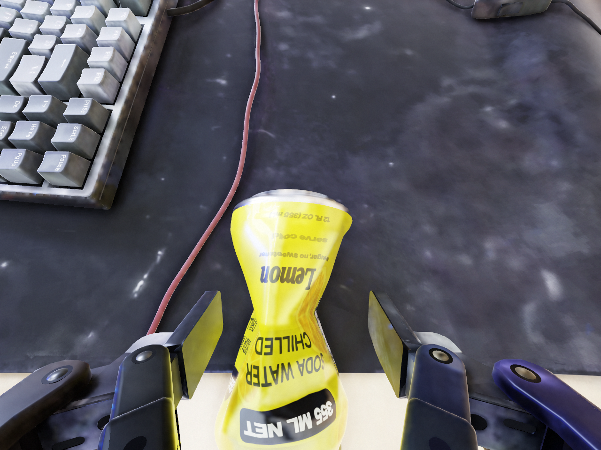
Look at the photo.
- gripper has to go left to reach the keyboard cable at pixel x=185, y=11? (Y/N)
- Y.
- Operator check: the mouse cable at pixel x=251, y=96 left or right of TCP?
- The mouse cable at pixel x=251, y=96? left.
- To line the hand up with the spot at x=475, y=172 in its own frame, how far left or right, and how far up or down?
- You'd move 15.4 centimetres right and 6.4 centimetres up.
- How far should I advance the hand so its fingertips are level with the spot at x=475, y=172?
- Roughly 10.1 centimetres.
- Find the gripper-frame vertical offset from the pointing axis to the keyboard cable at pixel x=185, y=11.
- It's 20.4 centimetres up.
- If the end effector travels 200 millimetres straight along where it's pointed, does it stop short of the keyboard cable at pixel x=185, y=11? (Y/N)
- N.
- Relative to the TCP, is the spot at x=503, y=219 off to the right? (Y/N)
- Y.
